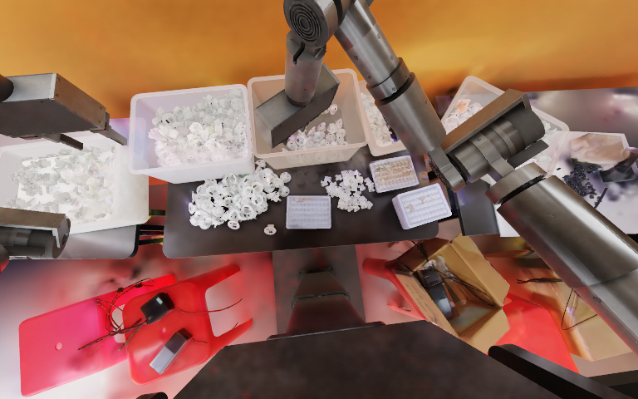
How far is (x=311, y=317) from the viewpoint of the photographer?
43.0 centimetres

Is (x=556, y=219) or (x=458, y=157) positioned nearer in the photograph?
(x=556, y=219)

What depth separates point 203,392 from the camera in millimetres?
193

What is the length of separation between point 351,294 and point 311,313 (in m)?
0.906

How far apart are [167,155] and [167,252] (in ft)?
0.875

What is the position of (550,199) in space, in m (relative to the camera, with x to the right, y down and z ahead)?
(0.293, -0.001, 0.291)

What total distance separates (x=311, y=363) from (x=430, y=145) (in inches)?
12.32

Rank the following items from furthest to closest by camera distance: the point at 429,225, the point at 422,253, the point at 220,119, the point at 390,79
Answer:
the point at 422,253 > the point at 429,225 > the point at 220,119 > the point at 390,79

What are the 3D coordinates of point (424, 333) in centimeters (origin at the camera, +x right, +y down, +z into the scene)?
(12.2, 15.4, 26.4)

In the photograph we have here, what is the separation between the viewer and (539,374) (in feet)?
0.591

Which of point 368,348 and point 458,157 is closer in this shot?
point 368,348

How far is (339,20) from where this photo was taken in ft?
0.798

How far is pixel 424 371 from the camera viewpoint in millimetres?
187

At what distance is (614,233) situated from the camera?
0.859ft

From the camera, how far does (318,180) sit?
2.307 ft

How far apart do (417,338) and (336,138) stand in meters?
0.574

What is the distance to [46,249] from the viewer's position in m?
0.390
